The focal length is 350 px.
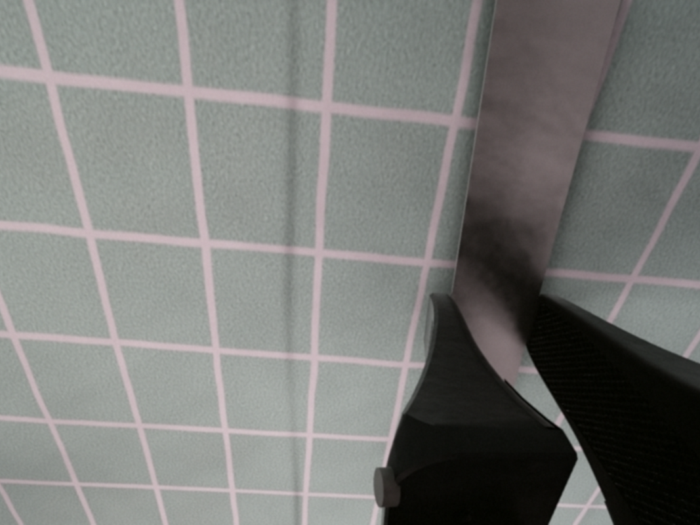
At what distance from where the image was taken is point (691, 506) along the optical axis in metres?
0.061

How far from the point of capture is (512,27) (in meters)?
0.081

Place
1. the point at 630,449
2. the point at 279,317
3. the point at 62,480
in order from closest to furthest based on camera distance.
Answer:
the point at 630,449 < the point at 279,317 < the point at 62,480

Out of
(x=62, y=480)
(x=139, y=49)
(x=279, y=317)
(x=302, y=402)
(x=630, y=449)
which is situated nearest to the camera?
(x=630, y=449)

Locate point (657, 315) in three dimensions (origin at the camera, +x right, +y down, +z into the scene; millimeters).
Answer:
(123, 21, 133)

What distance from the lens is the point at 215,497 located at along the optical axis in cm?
18.9

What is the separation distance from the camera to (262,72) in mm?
100

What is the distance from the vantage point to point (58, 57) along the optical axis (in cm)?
10.0

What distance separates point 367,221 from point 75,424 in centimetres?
16.5

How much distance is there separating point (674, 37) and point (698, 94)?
0.063 ft

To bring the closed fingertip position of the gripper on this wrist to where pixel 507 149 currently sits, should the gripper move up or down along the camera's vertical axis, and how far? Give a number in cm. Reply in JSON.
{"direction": "up", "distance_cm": 4.9}

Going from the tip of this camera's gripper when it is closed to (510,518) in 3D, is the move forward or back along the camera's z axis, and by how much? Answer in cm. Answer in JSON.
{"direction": "back", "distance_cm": 6.9}

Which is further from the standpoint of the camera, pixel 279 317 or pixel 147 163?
pixel 279 317

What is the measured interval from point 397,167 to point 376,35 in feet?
0.118

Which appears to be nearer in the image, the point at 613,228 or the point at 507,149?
the point at 507,149

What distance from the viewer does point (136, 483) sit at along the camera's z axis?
184 mm

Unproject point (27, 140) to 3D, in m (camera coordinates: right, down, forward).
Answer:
(-0.097, -0.037, 0.110)

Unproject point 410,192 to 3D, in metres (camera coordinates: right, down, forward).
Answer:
(0.020, -0.023, 0.114)

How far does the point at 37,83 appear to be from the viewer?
0.337 feet

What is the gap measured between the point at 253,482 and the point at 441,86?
200 mm

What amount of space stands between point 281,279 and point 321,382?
0.052m

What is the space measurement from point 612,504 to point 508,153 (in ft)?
0.298

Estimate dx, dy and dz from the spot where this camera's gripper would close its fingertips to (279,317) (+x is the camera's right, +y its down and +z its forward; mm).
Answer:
(-75, 3, 18)

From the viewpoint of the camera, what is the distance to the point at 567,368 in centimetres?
9.8

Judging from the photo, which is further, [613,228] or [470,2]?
[613,228]

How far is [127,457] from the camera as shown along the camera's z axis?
17.5cm

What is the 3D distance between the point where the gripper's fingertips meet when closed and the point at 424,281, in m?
0.025
